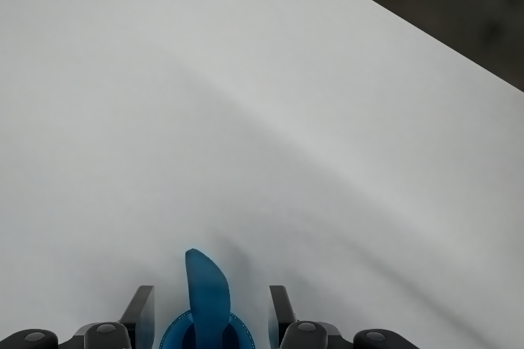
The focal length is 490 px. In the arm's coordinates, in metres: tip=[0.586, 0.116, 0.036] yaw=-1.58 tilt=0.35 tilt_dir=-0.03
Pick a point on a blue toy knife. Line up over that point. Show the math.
Blue toy knife: at (206, 319)
Where the gripper would land: (213, 309)
Error right in the image ≈ -0.003 m
Error up in the image ≈ -0.005 m
Image right, in the arm's axes = (cos(yaw), sin(yaw)) = (cos(-1.58), sin(-1.58)) = (-0.009, -1.000)
Image up, in the arm's axes = (-sin(yaw), cos(yaw)) = (1.000, -0.009)
Move = error right × image right + error up × image up = -0.003 × (-0.009, -1.000) + (-0.005) × (1.000, -0.009) = (-0.005, 0.003) m
Goal = tip + move = (0.586, 0.116) + (-0.005, 0.003) = (0.581, 0.119) m
Distance to move = √((-0.005)² + 0.003²) = 0.006 m
Lined up before the move (within 0.02 m)? 0.006 < 0.02, so yes
